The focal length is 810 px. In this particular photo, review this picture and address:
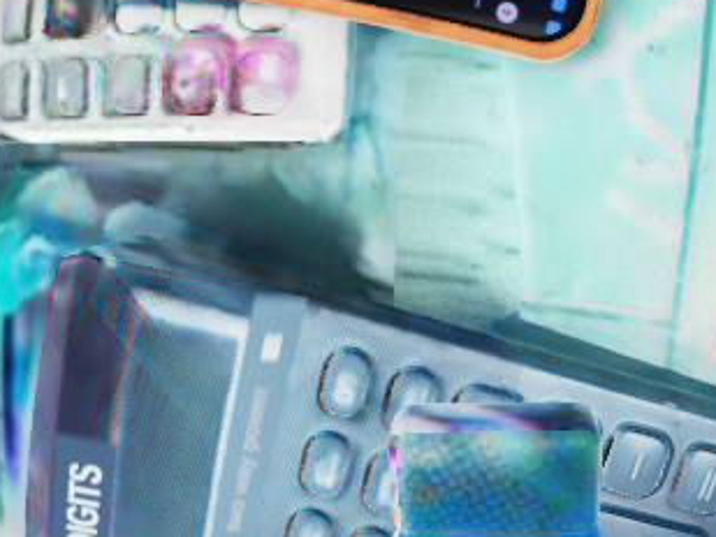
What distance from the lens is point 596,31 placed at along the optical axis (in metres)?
0.193

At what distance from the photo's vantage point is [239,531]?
216mm

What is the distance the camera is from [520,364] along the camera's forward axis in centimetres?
19.7

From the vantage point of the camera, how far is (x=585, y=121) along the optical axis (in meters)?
0.197

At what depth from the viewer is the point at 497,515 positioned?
74 millimetres

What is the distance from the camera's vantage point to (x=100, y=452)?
203 mm

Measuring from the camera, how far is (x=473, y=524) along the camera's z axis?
7.4 cm

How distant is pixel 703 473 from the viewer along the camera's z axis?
0.189 m

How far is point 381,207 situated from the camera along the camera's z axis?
21.2 cm
